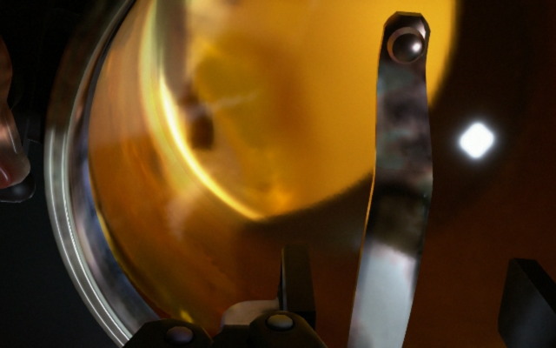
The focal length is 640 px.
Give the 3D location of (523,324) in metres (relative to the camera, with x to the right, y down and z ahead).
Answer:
(0.058, 0.036, 0.151)

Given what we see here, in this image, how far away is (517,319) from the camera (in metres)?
0.15

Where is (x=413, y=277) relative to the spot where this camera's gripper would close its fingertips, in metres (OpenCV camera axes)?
(0.003, -0.001, 0.002)

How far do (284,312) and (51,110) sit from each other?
0.380 ft

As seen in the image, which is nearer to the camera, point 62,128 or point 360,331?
point 360,331

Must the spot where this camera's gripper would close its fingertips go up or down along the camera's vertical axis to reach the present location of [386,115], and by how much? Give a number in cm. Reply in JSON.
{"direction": "up", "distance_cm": 4.4}

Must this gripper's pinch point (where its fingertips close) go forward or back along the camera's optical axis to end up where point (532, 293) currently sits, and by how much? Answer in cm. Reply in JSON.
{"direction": "back", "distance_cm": 2.2}

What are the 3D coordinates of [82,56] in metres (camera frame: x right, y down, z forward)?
(-0.059, -0.035, 0.191)

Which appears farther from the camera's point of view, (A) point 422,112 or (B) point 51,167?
(B) point 51,167

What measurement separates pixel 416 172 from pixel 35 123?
0.13m

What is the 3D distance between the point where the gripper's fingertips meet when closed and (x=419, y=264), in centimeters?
0.7

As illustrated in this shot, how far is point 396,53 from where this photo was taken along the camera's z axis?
17.1cm

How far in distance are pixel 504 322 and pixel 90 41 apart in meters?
0.14

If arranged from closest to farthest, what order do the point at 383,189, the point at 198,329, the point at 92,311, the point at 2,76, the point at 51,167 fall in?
1. the point at 198,329
2. the point at 383,189
3. the point at 2,76
4. the point at 51,167
5. the point at 92,311

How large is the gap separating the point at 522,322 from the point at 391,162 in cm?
4.9

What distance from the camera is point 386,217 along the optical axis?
163 mm

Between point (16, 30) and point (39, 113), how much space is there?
2.8 cm

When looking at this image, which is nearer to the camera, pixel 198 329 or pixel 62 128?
pixel 198 329

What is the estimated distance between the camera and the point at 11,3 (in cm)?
18.9

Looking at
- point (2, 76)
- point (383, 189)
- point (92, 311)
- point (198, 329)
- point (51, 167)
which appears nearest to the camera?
point (198, 329)

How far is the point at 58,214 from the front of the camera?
21.7 cm

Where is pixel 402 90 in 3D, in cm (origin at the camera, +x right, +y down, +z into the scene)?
(3.4, -2.3, 17.2)

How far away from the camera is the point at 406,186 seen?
16.0 cm

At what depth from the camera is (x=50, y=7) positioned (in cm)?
19.4

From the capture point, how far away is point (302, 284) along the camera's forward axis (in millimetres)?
140

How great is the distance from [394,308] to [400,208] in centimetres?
3.1

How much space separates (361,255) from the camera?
16.9 cm
